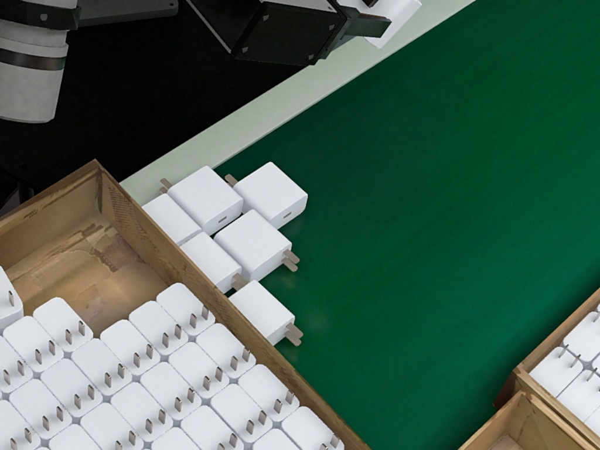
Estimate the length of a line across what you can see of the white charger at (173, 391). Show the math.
Actual span ≈ 2.8 cm
Edge pixels: (158, 403), (186, 382)
Apparent span = √((186 − 158)² + (403 − 382)²) = 35 px
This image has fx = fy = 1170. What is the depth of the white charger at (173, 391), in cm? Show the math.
Depth = focal length × actual span / apparent span = 1170 × 2.8 / 35 = 93.6 cm
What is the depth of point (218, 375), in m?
0.918
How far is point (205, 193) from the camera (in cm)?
106.3
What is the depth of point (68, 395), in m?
0.898
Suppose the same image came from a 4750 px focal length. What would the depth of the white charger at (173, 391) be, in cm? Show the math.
Depth = focal length × actual span / apparent span = 4750 × 2.8 / 35 = 380.0 cm
